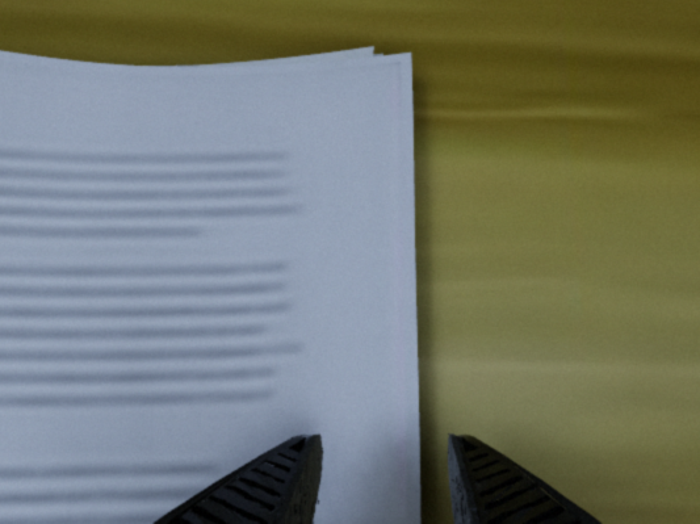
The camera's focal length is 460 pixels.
- vertical fingertip jog to the spot at (x=677, y=62) in wrist frame (m): 0.086 up
- the spot at (x=642, y=413) left/right of gripper: right
- end effector lateral offset to the spot at (x=677, y=62) (m): 0.114 to the right
- remaining gripper advance to the spot at (x=642, y=413) (m): 0.040
